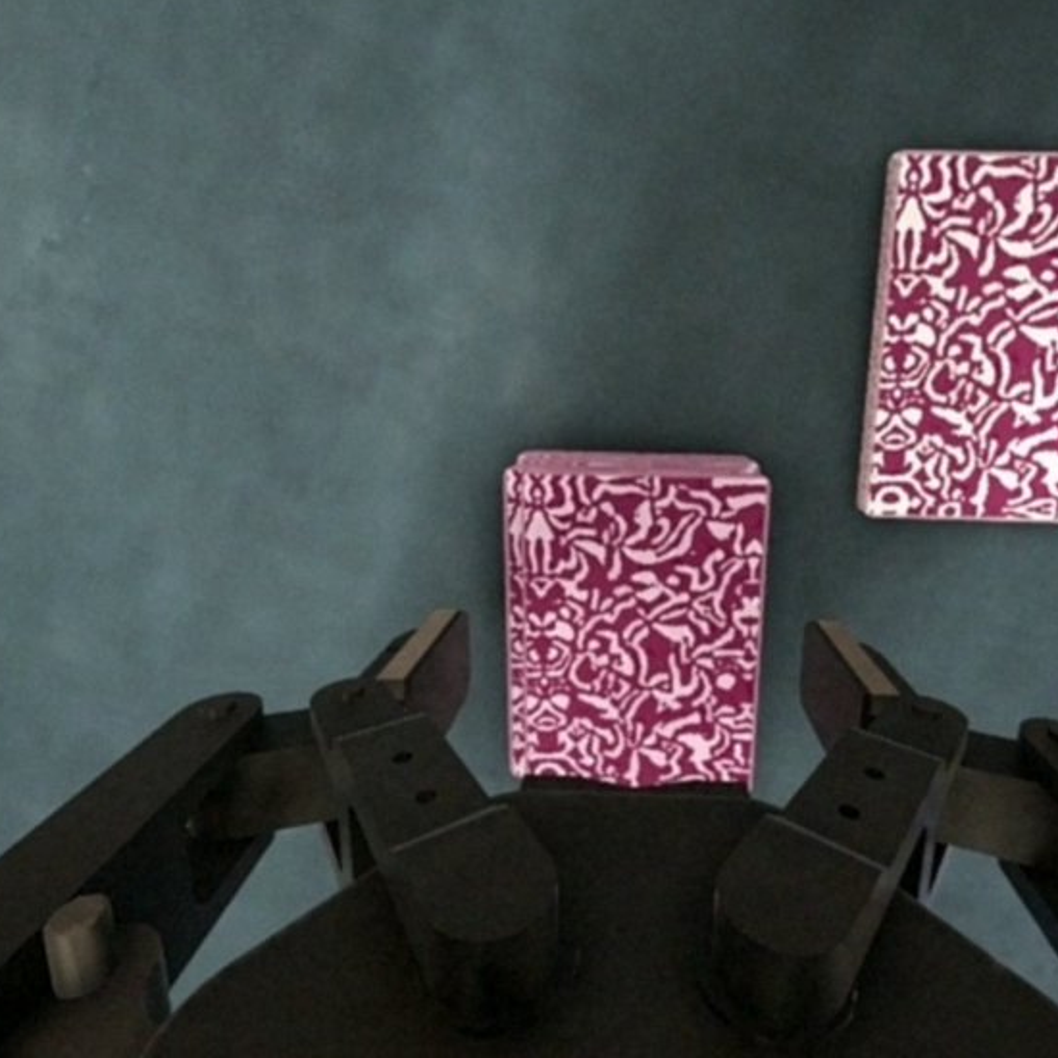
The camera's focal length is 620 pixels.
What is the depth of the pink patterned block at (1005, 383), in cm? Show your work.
Actual size ≈ 9.0 cm
Edge pixels: (992, 521), (1027, 152)
Size in pixels = √((1027 − 992)² + (521 − 152)²) = 371 px
Distance from the camera = focal length × actual size ÷ size in pixels = 620 × 9.0 ÷ 371 = 15.0 cm
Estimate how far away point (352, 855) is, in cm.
8.1
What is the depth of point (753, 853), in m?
0.06
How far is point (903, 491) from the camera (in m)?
0.16
